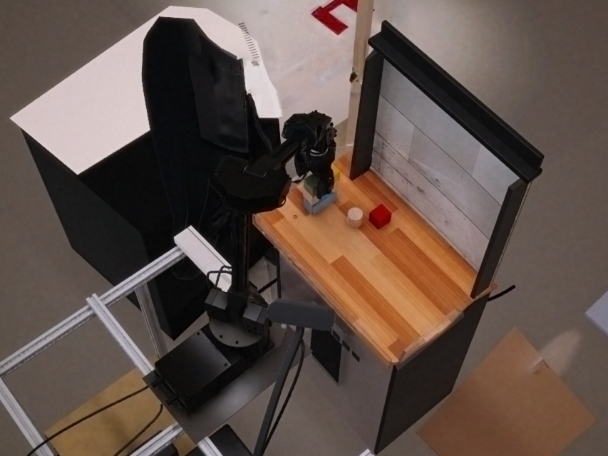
Q1. What's the depth of the black box at (108, 203) in this frame, in m? Tell me briefly.
A1. That's 1.77 metres.

Q2. Give me the range from the camera to the surface at (200, 222). Measure in m. Tell me briefly.
A2. 1.80 metres or so.

Q3. i need the depth for the surface at (403, 389)
Measure in m. Tell me briefly.
A3. Estimated at 1.73 metres.

Q4. How much is the distance from the blue block at (316, 208) to the black box at (108, 203), in m? Tell me briefly.
A4. Looks like 0.42 metres.

Q5. Less than 3.2 metres between the lens and the blue block at (316, 208)? (Y/N)
A5. Y.

Q6. i need the depth for the surface at (240, 137)
Measure in m. Tell me briefly.
A6. Around 1.80 metres.

Q7. For this image, determine the depth of the surface at (179, 114). Measure in m. Tell me briefly.
A7. Somewhere near 1.85 metres.

